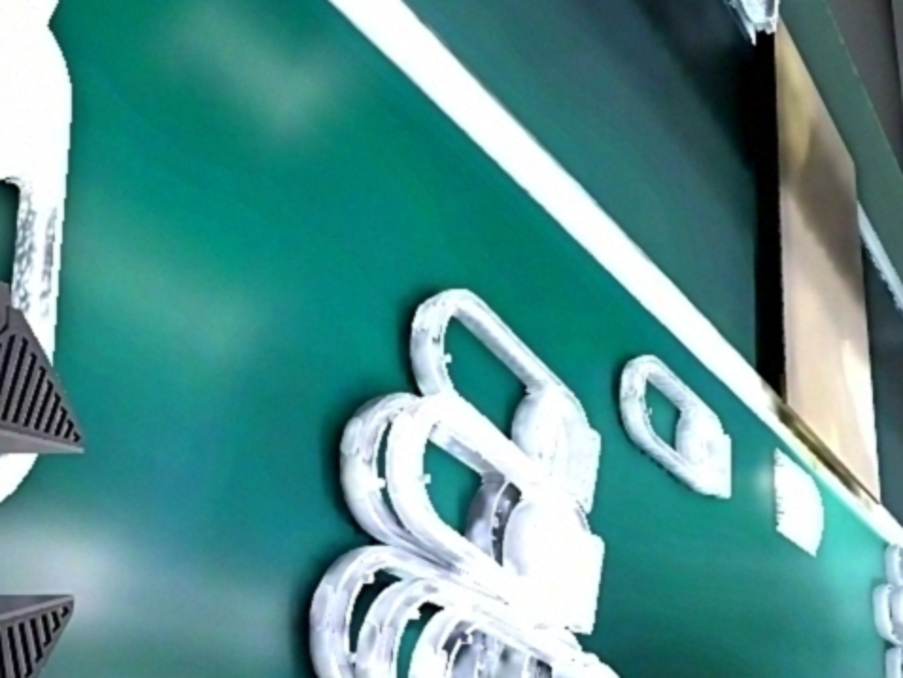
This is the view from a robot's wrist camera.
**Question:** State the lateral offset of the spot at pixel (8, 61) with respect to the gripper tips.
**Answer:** Left: 3.4 cm.

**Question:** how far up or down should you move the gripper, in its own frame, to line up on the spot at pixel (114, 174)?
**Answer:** Up: 11.6 cm.

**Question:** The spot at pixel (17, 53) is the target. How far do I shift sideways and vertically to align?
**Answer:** Left: 3.2 cm, then up: 14.5 cm.

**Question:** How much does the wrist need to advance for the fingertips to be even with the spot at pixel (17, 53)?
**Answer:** 3.8 cm.

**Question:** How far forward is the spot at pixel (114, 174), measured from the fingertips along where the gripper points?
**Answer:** 6.9 cm.

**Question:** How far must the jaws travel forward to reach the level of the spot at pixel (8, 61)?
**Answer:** 3.6 cm.

